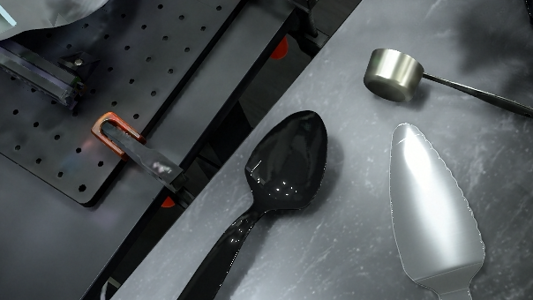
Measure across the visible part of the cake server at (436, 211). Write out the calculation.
Real size ≈ 5.6 cm
Endpoints: (392, 224), (467, 202)
Apparent size = √((467 - 392)² + (224 - 202)²) = 78 px
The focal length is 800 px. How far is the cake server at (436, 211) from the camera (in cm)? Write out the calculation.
Distance = focal length × real size / apparent size = 800 × 5.6 / 78 = 57.4 cm
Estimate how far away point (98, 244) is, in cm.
68.1
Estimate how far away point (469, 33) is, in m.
0.64
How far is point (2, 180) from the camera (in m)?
0.71
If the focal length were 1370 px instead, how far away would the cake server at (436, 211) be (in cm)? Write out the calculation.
Distance = focal length × real size / apparent size = 1370 × 5.6 / 78 = 98.4 cm
